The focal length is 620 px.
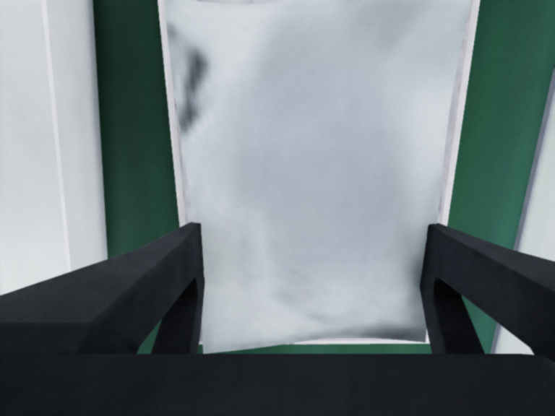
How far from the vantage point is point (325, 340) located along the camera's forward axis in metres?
0.18

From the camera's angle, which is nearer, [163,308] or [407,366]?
[407,366]

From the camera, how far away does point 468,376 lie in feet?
0.20

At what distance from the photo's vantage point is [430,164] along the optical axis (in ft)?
0.43

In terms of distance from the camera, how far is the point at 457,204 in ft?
0.63

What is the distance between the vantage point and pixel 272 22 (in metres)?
0.12

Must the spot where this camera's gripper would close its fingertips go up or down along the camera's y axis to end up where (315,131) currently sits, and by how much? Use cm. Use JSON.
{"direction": "up", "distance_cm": 2.4}

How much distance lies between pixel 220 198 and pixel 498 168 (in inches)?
3.78

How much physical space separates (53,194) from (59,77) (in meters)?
0.03

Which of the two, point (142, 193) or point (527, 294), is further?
point (142, 193)

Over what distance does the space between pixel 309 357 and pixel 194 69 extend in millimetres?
73

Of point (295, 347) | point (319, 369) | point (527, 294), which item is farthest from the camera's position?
point (295, 347)

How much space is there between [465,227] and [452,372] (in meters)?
0.14

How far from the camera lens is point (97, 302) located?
7.6cm

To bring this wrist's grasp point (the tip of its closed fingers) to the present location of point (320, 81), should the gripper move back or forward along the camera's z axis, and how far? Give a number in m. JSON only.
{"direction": "back", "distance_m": 0.027}

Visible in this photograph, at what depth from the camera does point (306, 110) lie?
120mm

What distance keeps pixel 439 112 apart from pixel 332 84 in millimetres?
24

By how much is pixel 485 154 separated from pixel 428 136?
0.214 ft

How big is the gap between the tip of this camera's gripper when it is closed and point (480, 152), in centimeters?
7.0

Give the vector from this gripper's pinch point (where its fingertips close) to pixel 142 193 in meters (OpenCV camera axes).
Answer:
(-0.050, -0.014, 0.046)

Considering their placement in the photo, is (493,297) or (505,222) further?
(505,222)

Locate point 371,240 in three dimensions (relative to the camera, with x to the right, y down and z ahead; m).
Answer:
(0.020, 0.007, 0.135)

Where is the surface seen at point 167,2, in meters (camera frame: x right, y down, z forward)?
(-0.020, -0.038, 0.114)

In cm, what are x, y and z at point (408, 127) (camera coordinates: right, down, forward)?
(2.7, -1.6, 12.5)

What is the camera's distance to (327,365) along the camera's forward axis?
0.206 ft

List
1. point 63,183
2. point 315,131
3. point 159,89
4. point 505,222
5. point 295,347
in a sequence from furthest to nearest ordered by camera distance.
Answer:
point 295,347 → point 505,222 → point 159,89 → point 63,183 → point 315,131

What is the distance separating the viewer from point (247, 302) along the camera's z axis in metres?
0.15
